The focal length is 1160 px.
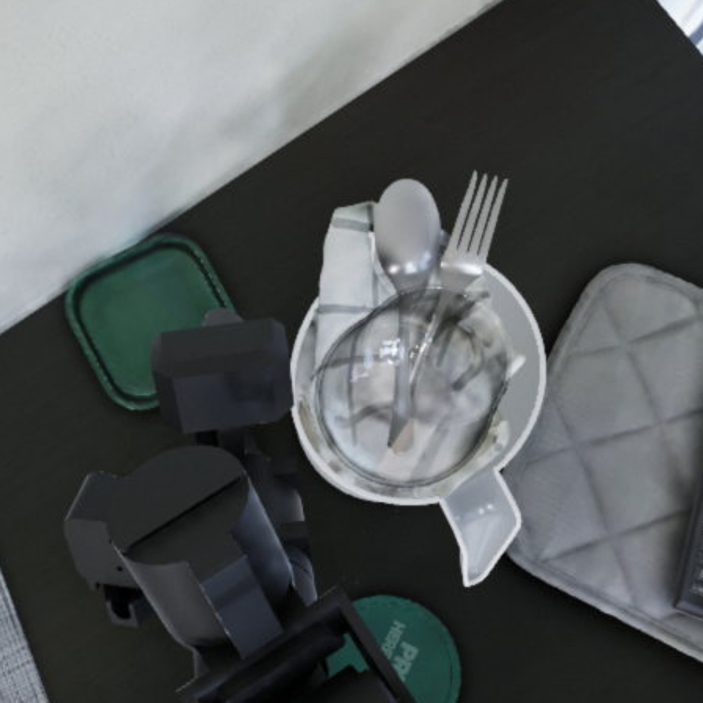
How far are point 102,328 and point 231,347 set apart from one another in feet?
0.655

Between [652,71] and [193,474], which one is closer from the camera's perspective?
[193,474]

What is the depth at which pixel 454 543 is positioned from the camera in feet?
2.251

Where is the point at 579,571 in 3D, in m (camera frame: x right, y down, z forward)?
(0.132, 0.128, 0.673)

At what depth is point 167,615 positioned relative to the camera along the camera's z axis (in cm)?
44.1

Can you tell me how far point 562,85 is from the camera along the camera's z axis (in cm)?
76.7

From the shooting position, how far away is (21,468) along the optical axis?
2.173 feet

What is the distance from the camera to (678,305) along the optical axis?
2.380ft

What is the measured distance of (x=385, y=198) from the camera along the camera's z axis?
58.6 cm

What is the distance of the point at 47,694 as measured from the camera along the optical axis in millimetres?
635

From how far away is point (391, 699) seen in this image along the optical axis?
433 mm

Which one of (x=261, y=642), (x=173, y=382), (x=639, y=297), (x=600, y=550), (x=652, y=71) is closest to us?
(x=261, y=642)

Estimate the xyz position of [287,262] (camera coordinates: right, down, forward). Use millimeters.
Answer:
(-39, -54, 714)

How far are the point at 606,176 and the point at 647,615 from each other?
277mm

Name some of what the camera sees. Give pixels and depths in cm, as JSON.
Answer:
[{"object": "spoon", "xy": [418, 245], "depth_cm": 58.7}, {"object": "fork", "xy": [460, 273], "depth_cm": 59.5}, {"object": "translucent jug", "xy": [473, 506], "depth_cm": 58.8}]

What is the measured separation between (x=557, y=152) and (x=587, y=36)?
0.086 meters

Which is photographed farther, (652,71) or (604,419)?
(652,71)

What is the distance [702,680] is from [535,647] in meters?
0.101
